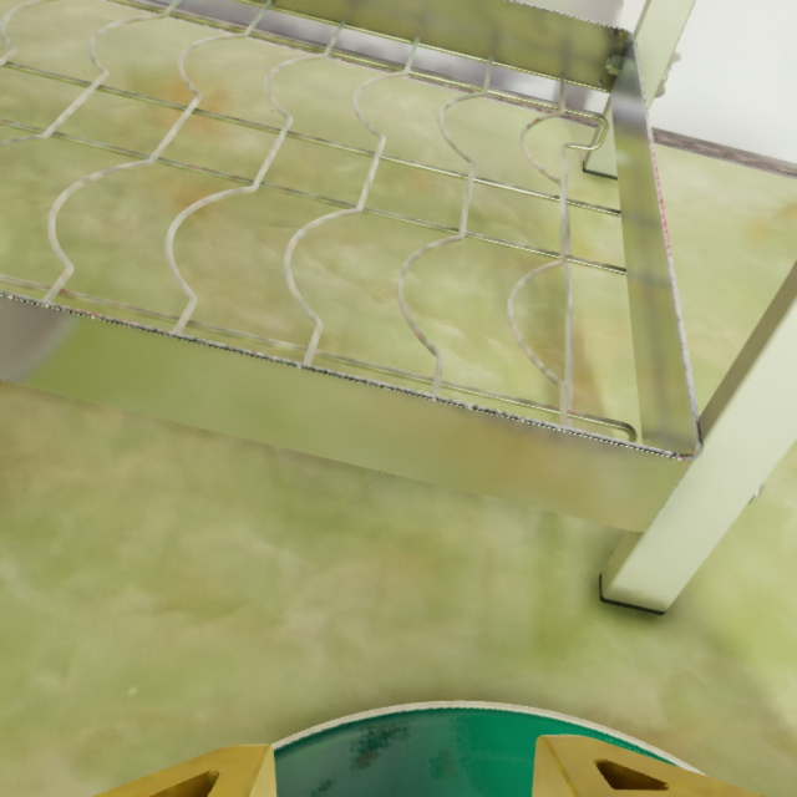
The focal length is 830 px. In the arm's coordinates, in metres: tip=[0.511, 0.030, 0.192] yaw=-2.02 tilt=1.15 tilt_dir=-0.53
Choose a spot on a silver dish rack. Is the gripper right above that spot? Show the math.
Silver dish rack: at (229, 386)
Going straight down, the gripper lands: below the image
Offset right in the image: about -0.030 m
Offset up in the image: about 0.111 m
Image right, in the arm's axes = (cos(yaw), sin(yaw)) = (cos(-2.02), sin(-2.02)) = (-0.434, -0.901)
Image up, in the arm's axes = (-sin(yaw), cos(yaw)) = (0.901, -0.434)
Move = offset right * image right + offset up * image up = -0.030 * (-0.434, -0.901) + 0.111 * (0.901, -0.434) = (0.113, -0.021) m
New position = tip + move = (0.511, 0.030) + (0.113, -0.021) = (0.624, 0.009) m
Length of the move = sqrt(0.113^2 + (-0.021)^2) = 0.115 m
Lined up (within 0.02 m)? 0.115 >= 0.02, so no
